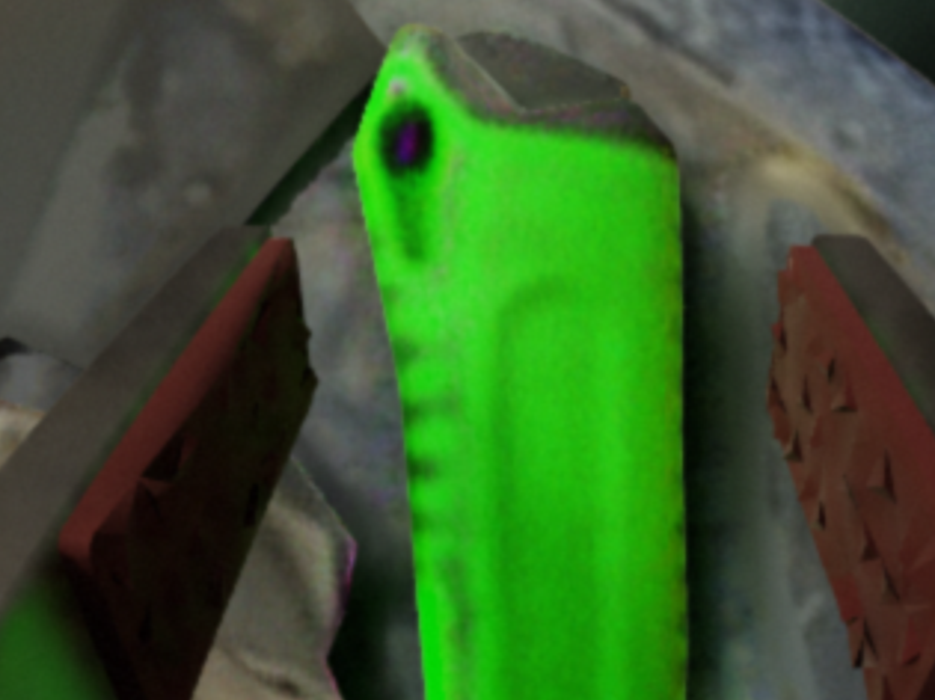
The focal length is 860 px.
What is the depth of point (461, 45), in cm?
9.5
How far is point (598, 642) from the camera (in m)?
0.080
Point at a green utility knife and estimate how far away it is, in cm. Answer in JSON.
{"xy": [553, 467], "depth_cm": 8.4}
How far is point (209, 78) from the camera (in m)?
0.106
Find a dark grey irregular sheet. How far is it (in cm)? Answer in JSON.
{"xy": [25, 173], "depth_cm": 10.3}
